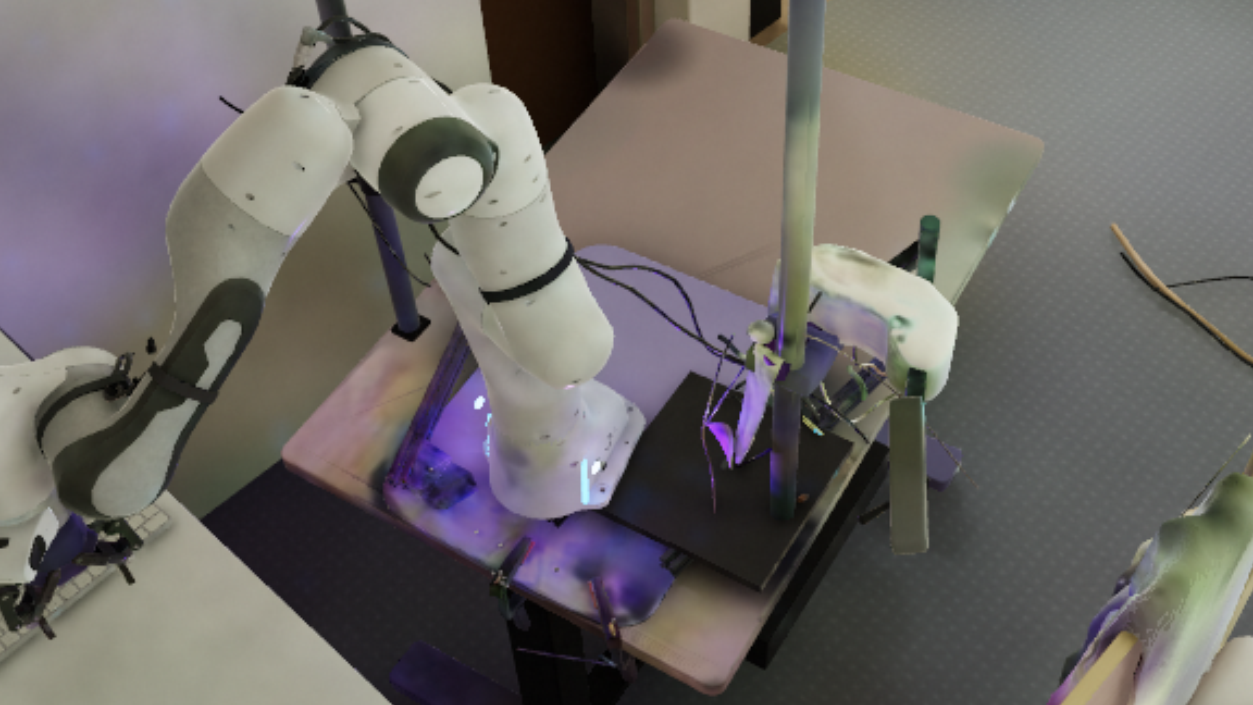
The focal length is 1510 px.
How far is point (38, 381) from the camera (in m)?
1.355
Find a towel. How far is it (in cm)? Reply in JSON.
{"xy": [1173, 629], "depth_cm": 156.1}
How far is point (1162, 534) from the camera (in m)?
1.645
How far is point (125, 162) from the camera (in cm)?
229.1
